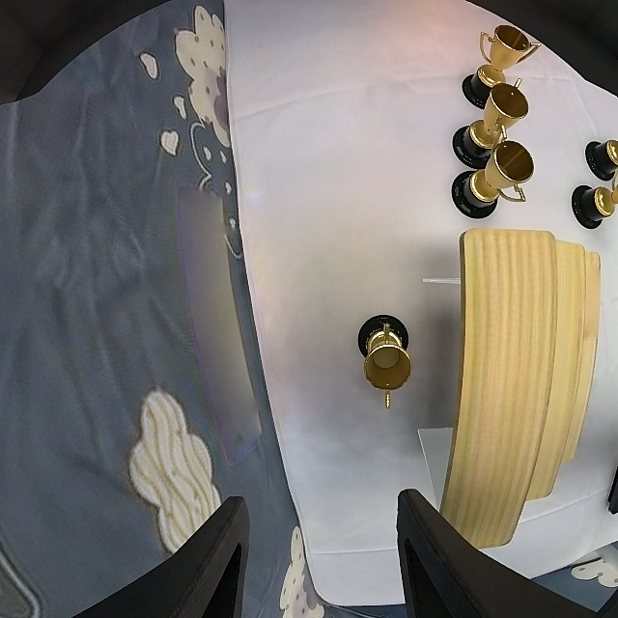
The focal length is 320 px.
Give me the fingertip distance to the gold trophy seen at [392, 358]. Report lengths in millimetres. Reply in plain English. Answer: Distance from the fingertips to the gold trophy seen at [392, 358]: 163 millimetres.
With a tolerance of 50 millimetres, is the gripper pointed at the spot at [497, 407]? Answer: No
Measure how far the spot at [579, 325] sits above or below the gripper's centerline in the wrist view. Report lengths in millimetres. Use a full sentence. Answer: In the end effector frame, the vertical misalignment between the approach axis and the spot at [579, 325] is 24 millimetres up.
Is the spot at [467, 340] inside 250 millimetres of the manipulator's finger tips? Answer: Yes
how far is the spot at [579, 325] off the gripper centerline, left or right? Report lengths in millimetres. Use a full sentence. Answer: Laterally, the spot at [579, 325] lies away from the gripper tips by 182 millimetres to the right.
